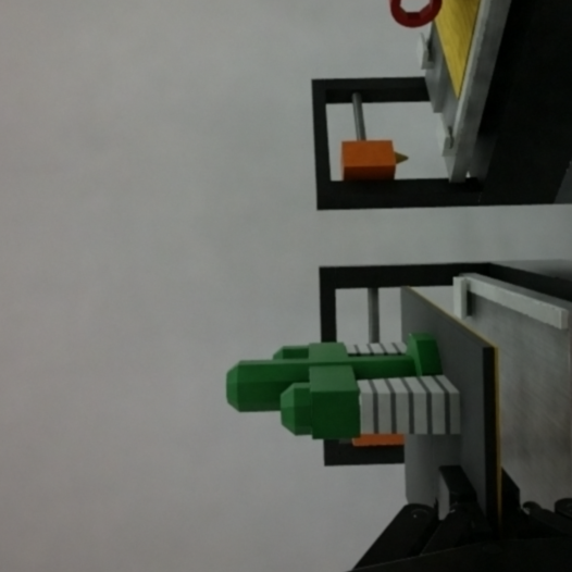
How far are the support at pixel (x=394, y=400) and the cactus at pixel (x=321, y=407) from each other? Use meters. About 0.021 meters, straight-line.
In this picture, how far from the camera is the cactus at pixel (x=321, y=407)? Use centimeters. The cactus at pixel (x=321, y=407) sits about 18.0 centimeters away.
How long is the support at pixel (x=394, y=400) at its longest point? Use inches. Estimated 1.1 inches.
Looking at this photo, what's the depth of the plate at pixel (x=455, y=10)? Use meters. About 0.364 meters.
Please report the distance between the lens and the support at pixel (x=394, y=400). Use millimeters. Maybe 179 millimeters.
